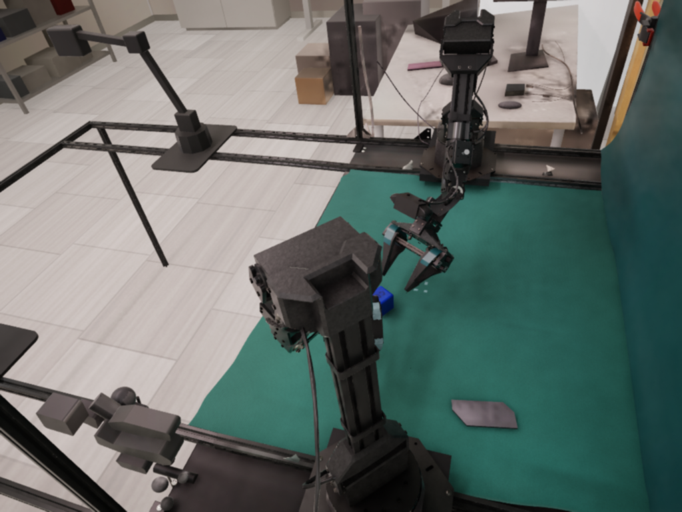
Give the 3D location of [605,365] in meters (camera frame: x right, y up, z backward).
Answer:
(0.467, -0.192, -0.819)

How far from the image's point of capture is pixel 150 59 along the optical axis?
1.37 metres

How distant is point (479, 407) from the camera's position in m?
0.78

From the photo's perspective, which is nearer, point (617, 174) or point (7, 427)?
point (7, 427)

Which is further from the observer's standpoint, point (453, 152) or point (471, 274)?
point (471, 274)

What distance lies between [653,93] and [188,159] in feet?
4.12

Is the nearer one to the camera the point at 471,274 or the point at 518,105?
the point at 471,274

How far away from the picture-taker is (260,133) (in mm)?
1589

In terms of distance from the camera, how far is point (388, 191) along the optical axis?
1.28 m

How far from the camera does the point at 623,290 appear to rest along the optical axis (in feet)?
3.03

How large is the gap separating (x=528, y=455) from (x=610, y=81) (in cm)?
215.9

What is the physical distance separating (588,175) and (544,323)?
562 millimetres

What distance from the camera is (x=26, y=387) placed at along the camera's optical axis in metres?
0.89

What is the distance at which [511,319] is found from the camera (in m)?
0.92

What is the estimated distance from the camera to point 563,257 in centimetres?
102.6

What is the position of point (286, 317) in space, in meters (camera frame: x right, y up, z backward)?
(-0.044, -0.050, -0.376)

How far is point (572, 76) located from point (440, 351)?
1.68 m

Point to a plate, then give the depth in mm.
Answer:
(500, 413), 767 mm
